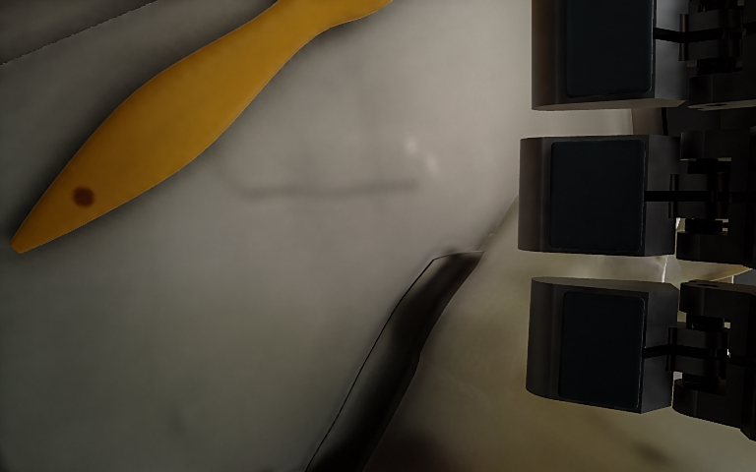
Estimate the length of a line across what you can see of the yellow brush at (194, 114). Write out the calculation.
Physical size ≈ 2.0 cm
Opposite edges: (160, 71), (215, 140)
Apparent size = √((215 - 160)² + (140 - 71)²) = 88 px
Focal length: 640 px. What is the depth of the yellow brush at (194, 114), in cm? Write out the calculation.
Distance = focal length × physical size / apparent size = 640 × 2.0 / 88 = 14.5 cm
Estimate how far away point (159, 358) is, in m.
0.17
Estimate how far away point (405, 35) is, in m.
0.19
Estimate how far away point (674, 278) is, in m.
0.22
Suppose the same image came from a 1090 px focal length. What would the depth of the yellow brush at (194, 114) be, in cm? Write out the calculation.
Distance = focal length × physical size / apparent size = 1090 × 2.0 / 88 = 24.8 cm
